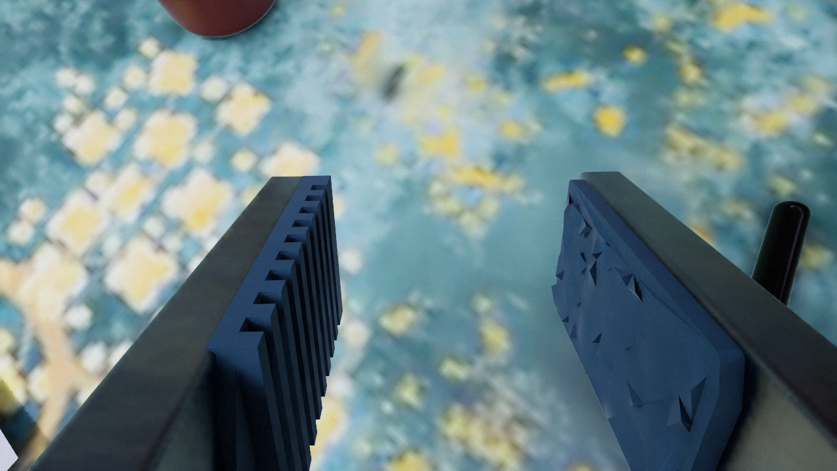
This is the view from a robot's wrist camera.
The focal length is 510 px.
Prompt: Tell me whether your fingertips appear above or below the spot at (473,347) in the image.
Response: above

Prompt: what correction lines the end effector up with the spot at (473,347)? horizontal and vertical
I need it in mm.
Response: right: 13mm, then down: 60mm

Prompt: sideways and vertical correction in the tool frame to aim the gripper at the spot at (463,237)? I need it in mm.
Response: right: 11mm, then down: 34mm

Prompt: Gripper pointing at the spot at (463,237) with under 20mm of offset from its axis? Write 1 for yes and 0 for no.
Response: 0

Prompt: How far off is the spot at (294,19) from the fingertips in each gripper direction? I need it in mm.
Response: left: 49mm, then up: 27mm, then forward: 136mm

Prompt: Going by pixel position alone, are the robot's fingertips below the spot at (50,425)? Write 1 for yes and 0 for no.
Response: 0

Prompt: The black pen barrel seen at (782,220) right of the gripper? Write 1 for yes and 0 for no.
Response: 1

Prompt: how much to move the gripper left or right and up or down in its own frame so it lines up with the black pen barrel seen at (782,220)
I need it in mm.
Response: right: 99mm, then down: 22mm

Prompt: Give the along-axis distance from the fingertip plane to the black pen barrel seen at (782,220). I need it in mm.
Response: 58mm

